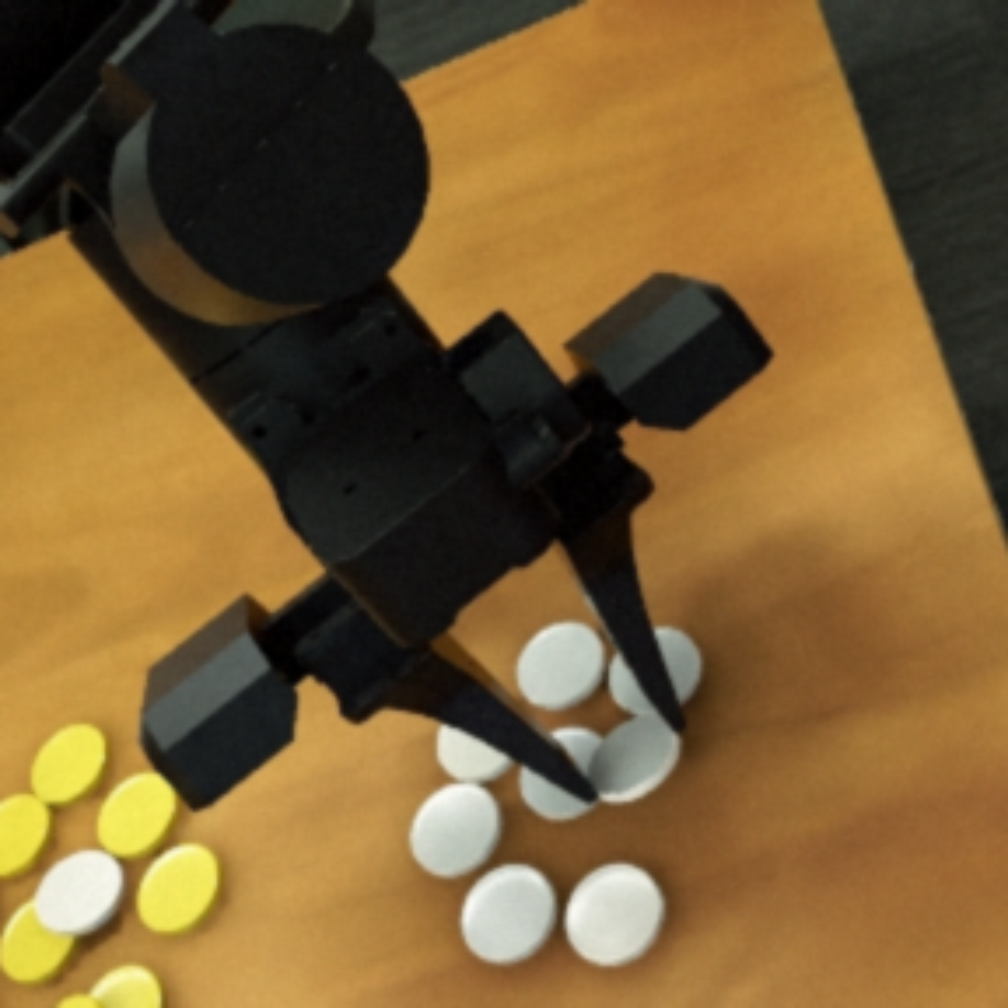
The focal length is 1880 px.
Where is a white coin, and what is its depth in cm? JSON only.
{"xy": [631, 761], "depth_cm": 52.0}
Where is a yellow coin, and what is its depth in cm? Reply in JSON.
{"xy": [183, 904], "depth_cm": 57.0}
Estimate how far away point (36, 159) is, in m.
0.411
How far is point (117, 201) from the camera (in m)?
0.407
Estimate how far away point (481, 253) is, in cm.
68.5
